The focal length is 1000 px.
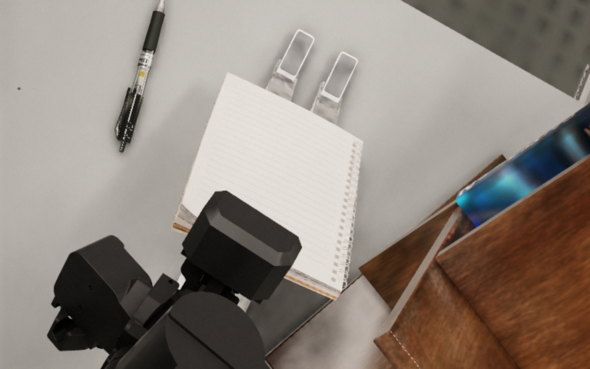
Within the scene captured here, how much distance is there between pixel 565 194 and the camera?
0.646 m

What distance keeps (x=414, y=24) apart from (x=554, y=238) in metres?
0.355

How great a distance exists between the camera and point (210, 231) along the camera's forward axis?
575 mm

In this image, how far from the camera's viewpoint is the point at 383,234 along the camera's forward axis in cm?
91.4

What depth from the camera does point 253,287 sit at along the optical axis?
23.13 inches

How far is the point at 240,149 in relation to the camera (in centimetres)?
77.4

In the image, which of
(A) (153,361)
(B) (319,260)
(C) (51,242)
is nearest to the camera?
(A) (153,361)

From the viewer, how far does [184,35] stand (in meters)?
0.899

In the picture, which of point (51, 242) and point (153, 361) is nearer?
point (153, 361)

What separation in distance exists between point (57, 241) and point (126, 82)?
0.495 ft

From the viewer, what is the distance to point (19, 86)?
85.8cm

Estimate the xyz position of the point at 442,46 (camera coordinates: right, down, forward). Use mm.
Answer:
(141, -132, 957)

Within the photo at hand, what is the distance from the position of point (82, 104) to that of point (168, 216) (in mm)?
123

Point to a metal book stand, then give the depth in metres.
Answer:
(343, 69), 0.908 metres

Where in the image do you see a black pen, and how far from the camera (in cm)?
(150, 38), 87.9 cm

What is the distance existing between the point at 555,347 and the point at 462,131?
31.2 centimetres

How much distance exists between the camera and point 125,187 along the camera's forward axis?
0.866m

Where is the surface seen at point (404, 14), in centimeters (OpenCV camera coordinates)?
(10.4, -16.2, 95.2)

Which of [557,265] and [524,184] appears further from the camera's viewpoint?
[524,184]
